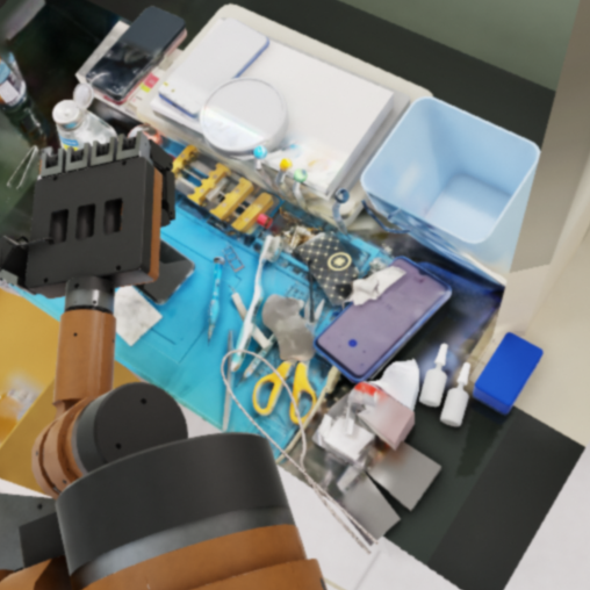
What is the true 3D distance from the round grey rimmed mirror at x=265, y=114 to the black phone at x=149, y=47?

It comes to 0.256 m.

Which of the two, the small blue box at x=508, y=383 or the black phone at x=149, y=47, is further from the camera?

The black phone is deeper.

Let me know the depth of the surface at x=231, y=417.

Roughly 0.940 m.

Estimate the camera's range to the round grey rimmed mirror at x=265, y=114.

Approximately 0.964 m.

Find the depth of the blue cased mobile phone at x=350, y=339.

The camera is 0.930 m from the blue cased mobile phone at x=350, y=339.

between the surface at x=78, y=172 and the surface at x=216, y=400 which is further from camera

The surface at x=216, y=400, I'd say.

